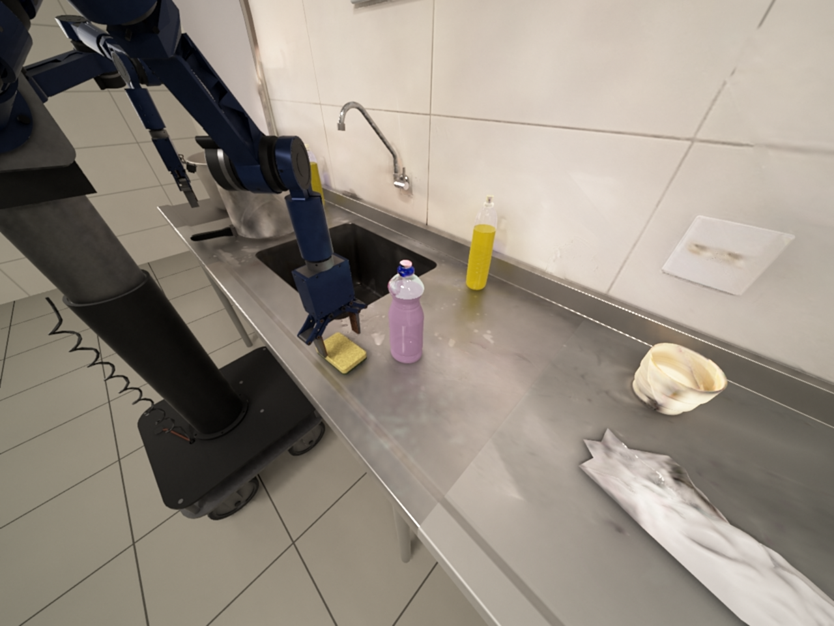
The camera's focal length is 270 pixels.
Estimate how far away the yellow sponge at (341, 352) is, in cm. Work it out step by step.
Actual span ~ 6.5 cm
Edges: (331, 365), (351, 341)
Span in pixels = sqrt((351 - 331)**2 + (365 - 341)**2) = 31 px
Distance = focal length * actual span / span in pixels = 270 * 6.5 / 31 = 56.6 cm
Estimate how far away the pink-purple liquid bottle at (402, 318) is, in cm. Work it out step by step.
Actual span ~ 6.7 cm
Edges: (388, 318), (424, 318)
Span in pixels = 424 - 388 = 36 px
Distance = focal length * actual span / span in pixels = 270 * 6.7 / 36 = 50.2 cm
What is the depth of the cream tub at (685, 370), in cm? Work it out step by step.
Actual span ~ 12.4 cm
Edges: (663, 414), (695, 351)
Span in pixels = sqrt((695 - 663)**2 + (414 - 351)**2) = 71 px
Distance = focal length * actual span / span in pixels = 270 * 12.4 / 71 = 47.2 cm
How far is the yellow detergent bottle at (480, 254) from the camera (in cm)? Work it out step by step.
Actual span ~ 21.6 cm
Edges: (475, 289), (488, 208)
Span in pixels = sqrt((488 - 475)**2 + (289 - 208)**2) = 82 px
Distance = focal length * actual span / span in pixels = 270 * 21.6 / 82 = 71.1 cm
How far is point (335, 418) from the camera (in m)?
0.466
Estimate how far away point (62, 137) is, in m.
0.396
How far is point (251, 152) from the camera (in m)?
0.306
